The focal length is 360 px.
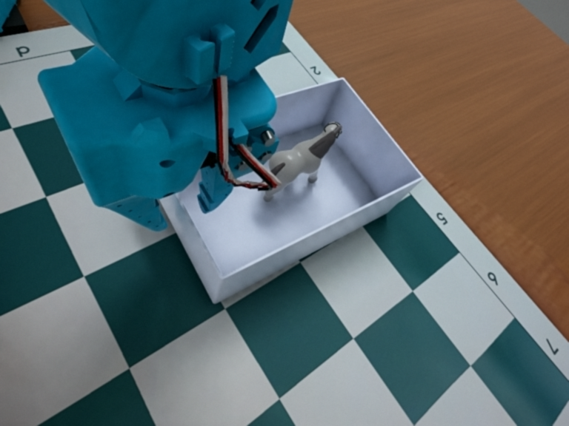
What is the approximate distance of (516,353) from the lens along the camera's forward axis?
0.243 metres

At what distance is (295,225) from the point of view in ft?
0.801

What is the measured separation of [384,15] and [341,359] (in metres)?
0.372

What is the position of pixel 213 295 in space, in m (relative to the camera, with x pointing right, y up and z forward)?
(-0.040, -0.046, 0.199)

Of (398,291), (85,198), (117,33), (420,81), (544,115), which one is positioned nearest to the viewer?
(117,33)

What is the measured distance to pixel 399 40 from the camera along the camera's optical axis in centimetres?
38.8

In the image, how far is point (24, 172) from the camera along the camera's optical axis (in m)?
0.219

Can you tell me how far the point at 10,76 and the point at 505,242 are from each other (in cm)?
39.0

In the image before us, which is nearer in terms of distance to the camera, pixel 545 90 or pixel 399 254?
pixel 399 254

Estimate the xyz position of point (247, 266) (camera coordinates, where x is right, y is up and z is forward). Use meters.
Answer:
(-0.018, -0.026, 0.173)

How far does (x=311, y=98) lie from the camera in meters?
0.254

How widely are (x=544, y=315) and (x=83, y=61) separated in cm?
32.0

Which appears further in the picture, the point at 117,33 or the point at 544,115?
the point at 544,115

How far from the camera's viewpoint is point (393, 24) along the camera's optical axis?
39.9cm

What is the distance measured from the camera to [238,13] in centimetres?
9.1

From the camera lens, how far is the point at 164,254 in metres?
0.216

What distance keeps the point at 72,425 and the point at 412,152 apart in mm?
298
